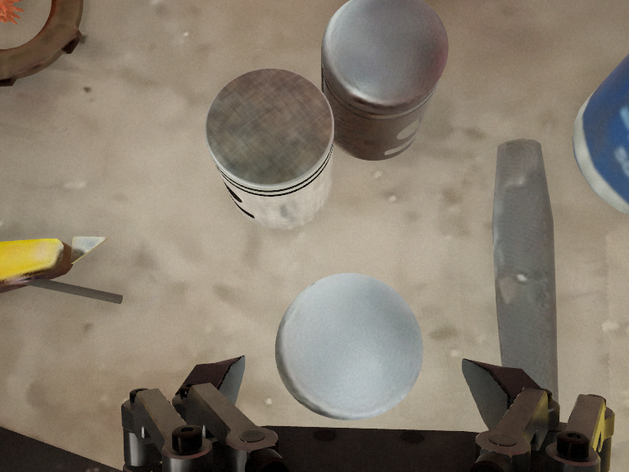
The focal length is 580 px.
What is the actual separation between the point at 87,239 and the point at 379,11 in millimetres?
182

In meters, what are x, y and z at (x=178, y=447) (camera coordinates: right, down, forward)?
(-0.027, 0.041, 0.114)

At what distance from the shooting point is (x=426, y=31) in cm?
26.1

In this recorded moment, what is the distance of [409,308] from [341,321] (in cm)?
2.8

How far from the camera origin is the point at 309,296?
233mm

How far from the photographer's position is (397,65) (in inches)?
10.16

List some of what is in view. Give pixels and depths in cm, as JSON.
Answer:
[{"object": "clutch friction plate", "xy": [34, 58], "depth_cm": 33.2}, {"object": "grey screwdriver", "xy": [65, 287], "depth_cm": 29.4}, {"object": "cylinder", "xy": [263, 110], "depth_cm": 24.7}]

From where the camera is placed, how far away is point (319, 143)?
245mm

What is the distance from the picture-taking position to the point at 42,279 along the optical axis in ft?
0.968

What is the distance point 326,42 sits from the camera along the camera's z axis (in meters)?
0.266

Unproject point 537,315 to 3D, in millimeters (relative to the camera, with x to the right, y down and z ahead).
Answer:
(103, 37, 268)

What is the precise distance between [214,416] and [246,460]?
0.77 inches

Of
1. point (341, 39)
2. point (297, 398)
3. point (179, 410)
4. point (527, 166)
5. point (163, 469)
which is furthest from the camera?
point (527, 166)

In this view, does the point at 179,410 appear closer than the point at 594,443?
No

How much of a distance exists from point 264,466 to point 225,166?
15.4 centimetres

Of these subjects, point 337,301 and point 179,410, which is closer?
point 179,410

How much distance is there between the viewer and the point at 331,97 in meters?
0.278

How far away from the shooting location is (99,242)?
11.64 inches
